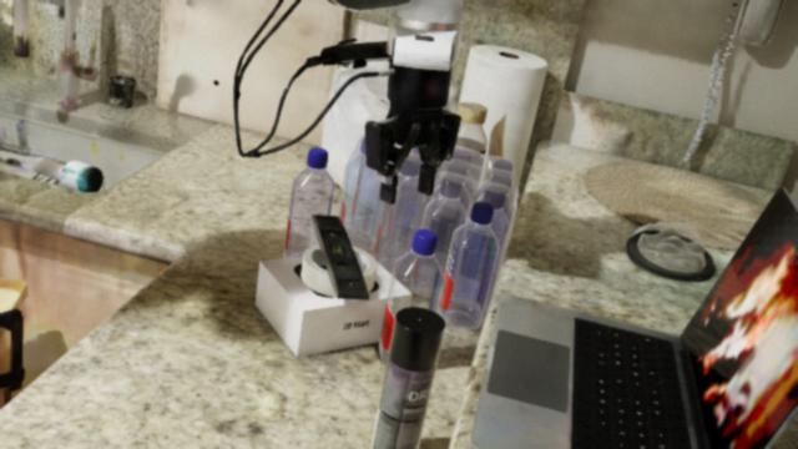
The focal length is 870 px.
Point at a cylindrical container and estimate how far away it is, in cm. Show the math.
Pixel: (398, 405)
Edge pixels: (379, 401), (426, 410)
Size in pixels = sqrt((426 - 379)^2 + (410 - 401)^2) = 48 px
Actual size ≈ 5.1 cm
Depth = focal length * actual size / size in pixels = 870 * 5.1 / 48 = 92.4 cm
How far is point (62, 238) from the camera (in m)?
1.40
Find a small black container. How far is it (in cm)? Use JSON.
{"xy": [124, 87], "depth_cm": 180.7}
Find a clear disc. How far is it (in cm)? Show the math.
Pixel: (680, 250)
Edge pixels: (626, 248), (709, 254)
Size in pixels = sqrt((709 - 626)^2 + (254 - 248)^2) = 83 px
Actual size ≈ 12.6 cm
Depth = focal length * actual size / size in pixels = 870 * 12.6 / 83 = 132.1 cm
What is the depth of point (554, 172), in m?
1.55
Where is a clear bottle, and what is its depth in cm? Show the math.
Pixel: (471, 267)
Edge pixels: (456, 327), (479, 224)
Size in pixels = sqrt((479 - 456)^2 + (327 - 224)^2) = 106 px
Actual size ≈ 15.4 cm
Depth = focal length * actual size / size in pixels = 870 * 15.4 / 106 = 126.4 cm
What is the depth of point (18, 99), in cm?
177.8
